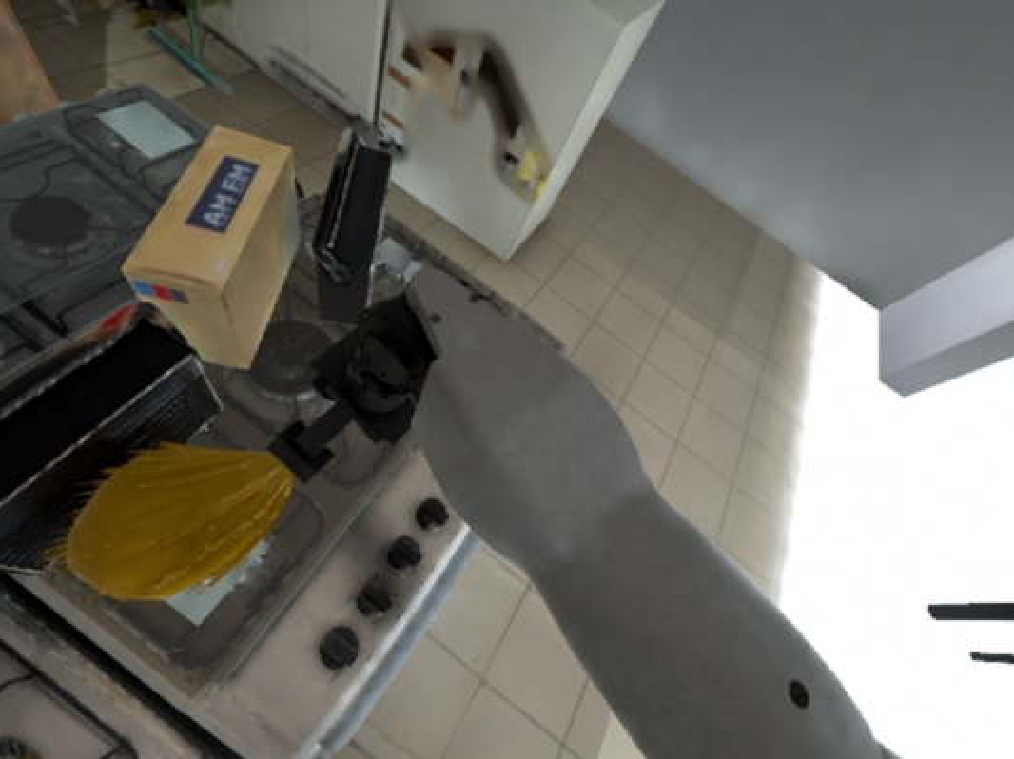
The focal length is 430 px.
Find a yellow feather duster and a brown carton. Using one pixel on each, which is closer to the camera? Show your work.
Yellow feather duster: pixel (118, 546), depth ≈ 32.7 cm
Brown carton: pixel (196, 234), depth ≈ 44.5 cm
Compare the depths: 32.7 < 44.5
Closer: yellow feather duster
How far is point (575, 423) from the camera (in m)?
0.24
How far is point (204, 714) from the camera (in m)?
0.43
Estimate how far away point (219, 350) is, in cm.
52.1
